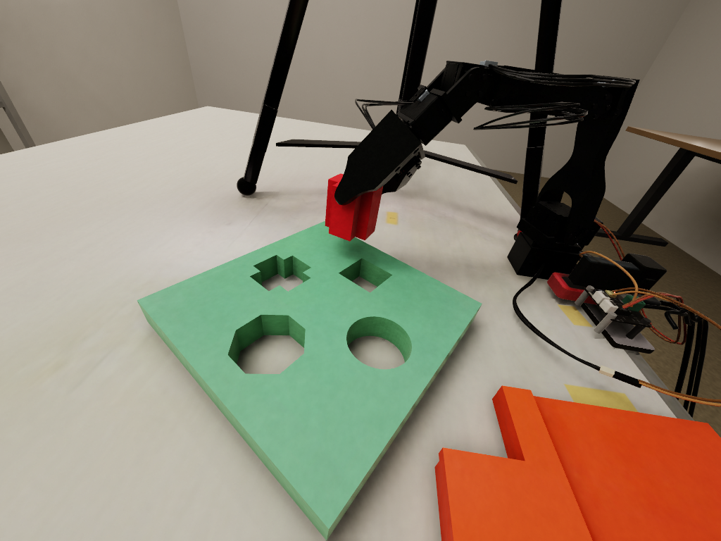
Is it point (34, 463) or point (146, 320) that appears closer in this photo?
point (34, 463)

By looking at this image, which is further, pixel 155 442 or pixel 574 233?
pixel 574 233

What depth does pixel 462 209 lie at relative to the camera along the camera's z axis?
42.2 cm

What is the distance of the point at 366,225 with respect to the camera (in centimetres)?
22.7

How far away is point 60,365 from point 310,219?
0.24m

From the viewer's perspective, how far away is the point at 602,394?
19.4cm

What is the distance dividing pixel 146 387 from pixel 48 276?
5.83 inches

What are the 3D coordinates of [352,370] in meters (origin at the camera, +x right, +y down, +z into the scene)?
(-0.005, 0.057, 0.161)

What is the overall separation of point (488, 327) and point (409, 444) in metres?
0.12

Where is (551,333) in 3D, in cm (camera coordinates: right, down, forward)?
(15.9, 5.2, 23.5)

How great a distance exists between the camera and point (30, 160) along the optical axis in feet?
1.26

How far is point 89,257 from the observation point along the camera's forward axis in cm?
24.4

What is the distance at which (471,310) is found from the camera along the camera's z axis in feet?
0.70

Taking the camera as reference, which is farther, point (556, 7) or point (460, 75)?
point (556, 7)

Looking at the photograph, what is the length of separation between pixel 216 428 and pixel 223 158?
1.488ft

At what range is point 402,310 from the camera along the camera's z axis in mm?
204

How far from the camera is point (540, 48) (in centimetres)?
27.1
